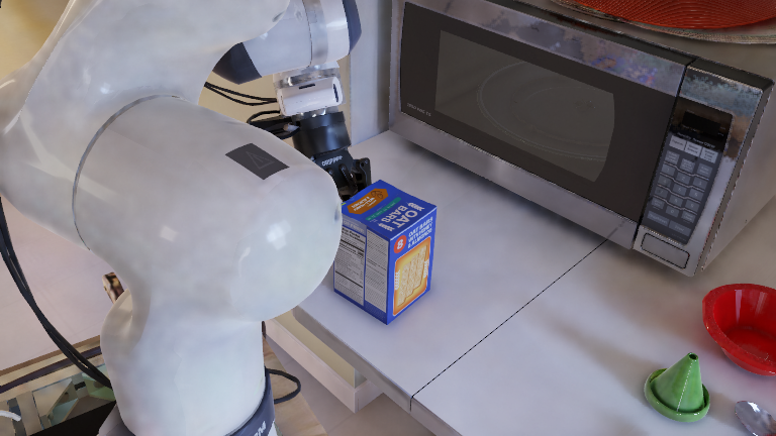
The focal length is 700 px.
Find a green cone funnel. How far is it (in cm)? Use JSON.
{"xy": [687, 400], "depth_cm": 76.4}
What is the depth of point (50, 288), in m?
1.975
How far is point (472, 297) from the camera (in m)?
0.924
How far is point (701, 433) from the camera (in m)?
0.759
